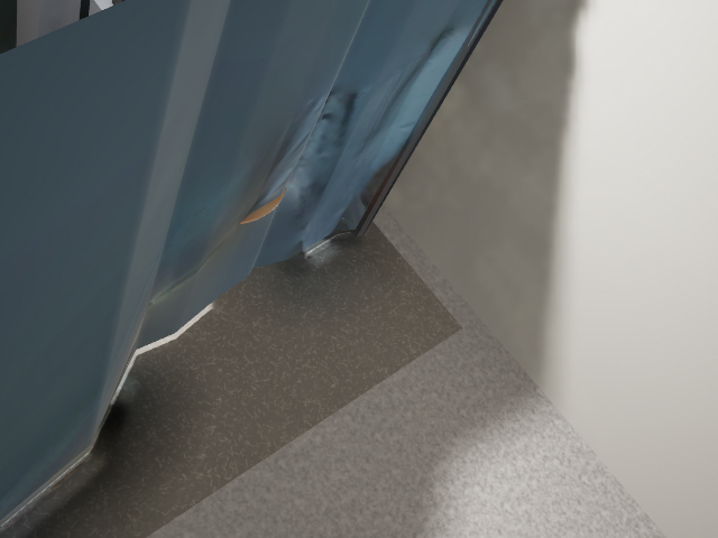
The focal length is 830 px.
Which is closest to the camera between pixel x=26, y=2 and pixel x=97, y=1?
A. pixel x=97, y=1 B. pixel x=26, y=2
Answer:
A
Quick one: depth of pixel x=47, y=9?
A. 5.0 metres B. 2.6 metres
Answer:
B
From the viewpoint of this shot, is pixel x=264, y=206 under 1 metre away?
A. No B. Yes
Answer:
A
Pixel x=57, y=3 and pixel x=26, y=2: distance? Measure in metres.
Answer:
0.1 metres
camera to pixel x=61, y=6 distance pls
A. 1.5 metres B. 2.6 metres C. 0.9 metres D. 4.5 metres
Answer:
B
